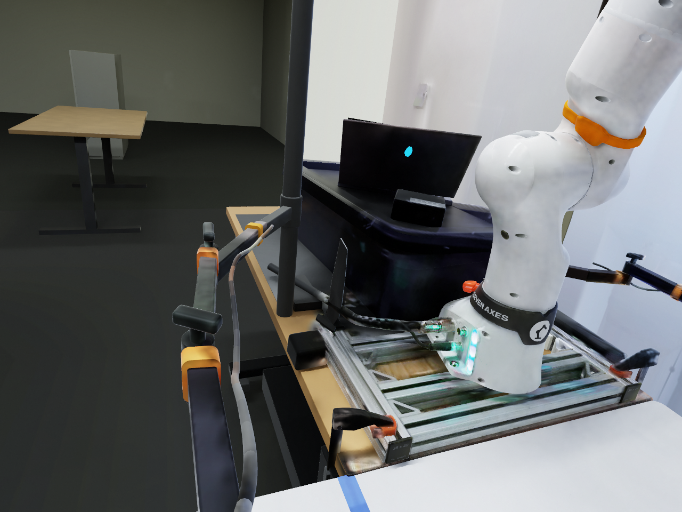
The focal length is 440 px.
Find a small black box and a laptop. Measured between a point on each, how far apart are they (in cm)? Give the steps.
Small black box: at (427, 216), depth ~ 91.7 cm
Laptop: at (446, 157), depth ~ 101.1 cm
Difference across the image ~ 15.9 cm
Depth difference = 101.1 - 91.7 = 9.4 cm
Straight-line distance = sqrt(difference across the image**2 + depth difference**2) = sqrt(15.9**2 + 9.4**2) = 18.5 cm
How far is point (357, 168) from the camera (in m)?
1.08
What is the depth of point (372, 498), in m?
0.55
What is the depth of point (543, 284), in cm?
62.4
